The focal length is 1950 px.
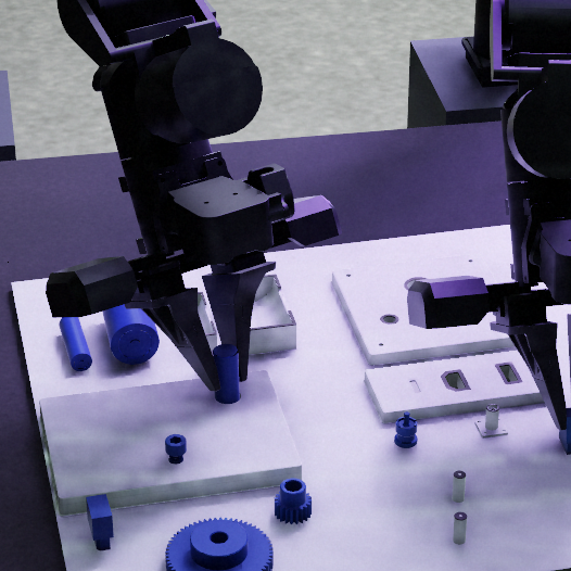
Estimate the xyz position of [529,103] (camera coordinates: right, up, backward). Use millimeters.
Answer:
(139, 104, -1111)

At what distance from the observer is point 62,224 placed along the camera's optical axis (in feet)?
4.847

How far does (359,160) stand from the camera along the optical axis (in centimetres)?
156.2

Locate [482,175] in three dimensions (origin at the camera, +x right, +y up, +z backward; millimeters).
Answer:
(156, 87, -1540)

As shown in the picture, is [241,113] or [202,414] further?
[202,414]

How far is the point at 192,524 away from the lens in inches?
45.24

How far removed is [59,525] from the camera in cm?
116.4

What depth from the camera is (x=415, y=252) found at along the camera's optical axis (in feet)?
4.689

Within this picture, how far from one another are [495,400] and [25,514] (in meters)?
0.310

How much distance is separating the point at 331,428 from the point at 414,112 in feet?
1.908

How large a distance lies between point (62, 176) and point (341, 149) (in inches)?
8.88

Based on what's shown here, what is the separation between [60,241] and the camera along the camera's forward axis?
1.456 meters

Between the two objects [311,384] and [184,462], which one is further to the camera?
[311,384]

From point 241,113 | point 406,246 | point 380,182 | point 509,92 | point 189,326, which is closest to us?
point 241,113

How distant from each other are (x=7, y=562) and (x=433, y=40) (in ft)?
2.555

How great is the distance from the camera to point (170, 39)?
3.781 ft

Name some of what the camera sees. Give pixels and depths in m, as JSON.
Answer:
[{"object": "blue peg", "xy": [227, 353], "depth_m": 1.231}, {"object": "thin blue rod", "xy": [78, 349], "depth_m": 1.298}]

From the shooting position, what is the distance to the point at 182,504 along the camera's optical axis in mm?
1181
